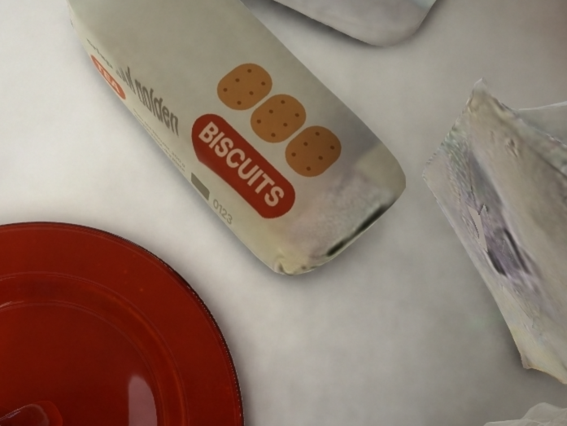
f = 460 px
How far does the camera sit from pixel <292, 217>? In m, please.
approximately 0.253 m

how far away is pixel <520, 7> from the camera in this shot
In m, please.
approximately 0.398 m

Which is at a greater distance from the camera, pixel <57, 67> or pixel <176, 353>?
pixel <57, 67>

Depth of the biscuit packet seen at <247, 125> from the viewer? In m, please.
approximately 0.266 m

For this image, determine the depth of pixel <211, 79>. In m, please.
approximately 0.275 m

